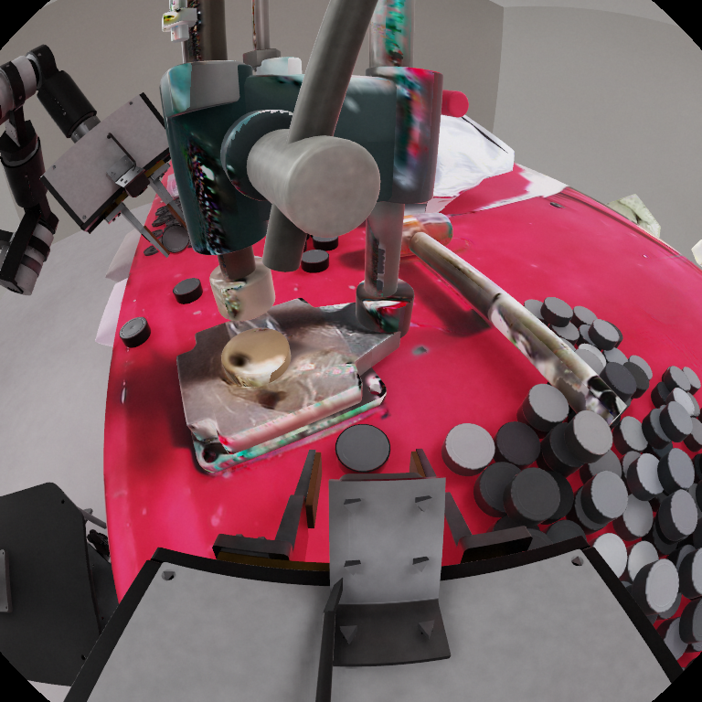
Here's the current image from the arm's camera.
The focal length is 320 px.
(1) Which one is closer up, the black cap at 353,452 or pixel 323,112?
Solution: pixel 323,112
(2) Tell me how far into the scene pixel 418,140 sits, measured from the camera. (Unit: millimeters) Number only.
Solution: 145
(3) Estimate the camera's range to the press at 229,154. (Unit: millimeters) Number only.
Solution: 96
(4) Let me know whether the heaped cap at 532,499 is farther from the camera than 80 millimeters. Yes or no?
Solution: yes
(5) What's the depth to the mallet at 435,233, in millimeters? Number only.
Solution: 360
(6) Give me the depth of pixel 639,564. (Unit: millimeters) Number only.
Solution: 112
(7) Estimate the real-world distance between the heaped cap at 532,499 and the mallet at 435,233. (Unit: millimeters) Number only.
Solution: 312
